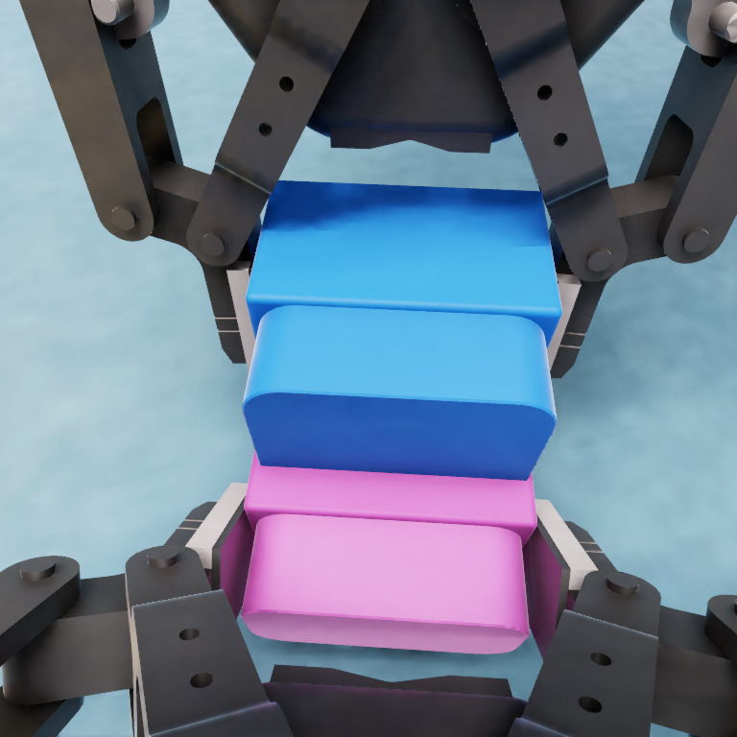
Out of pixel (603, 87) and the blue toy block at pixel (358, 297), the one further from the camera is pixel (603, 87).
The depth of the pink toy block at pixel (407, 545) is 12.3 centimetres.
From the camera's viewpoint, the closer of pixel (0, 432) and pixel (485, 340) is pixel (485, 340).
Measured in 3D, the distance from the blue toy block at pixel (358, 297) to the pink toy block at pixel (407, 545) is 5.2 centimetres.
